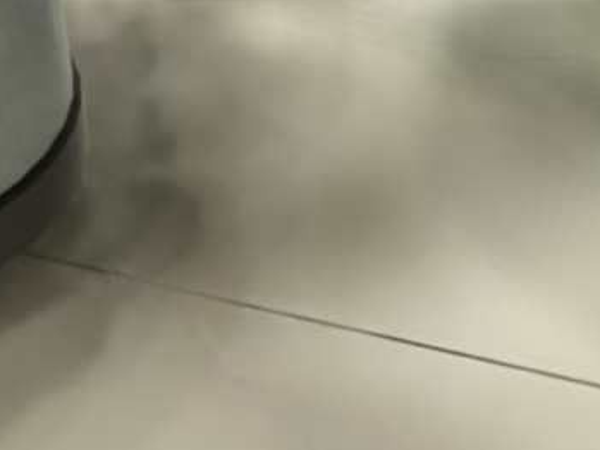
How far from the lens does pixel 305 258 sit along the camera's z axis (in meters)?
0.660

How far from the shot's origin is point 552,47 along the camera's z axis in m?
0.851

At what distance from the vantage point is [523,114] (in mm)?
781

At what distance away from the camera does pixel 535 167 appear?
28.90 inches

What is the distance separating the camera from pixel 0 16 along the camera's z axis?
0.502 meters

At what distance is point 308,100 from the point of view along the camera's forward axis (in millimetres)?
788

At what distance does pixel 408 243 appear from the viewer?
67.3cm

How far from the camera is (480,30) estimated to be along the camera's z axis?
2.850 feet

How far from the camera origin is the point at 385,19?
0.879 meters
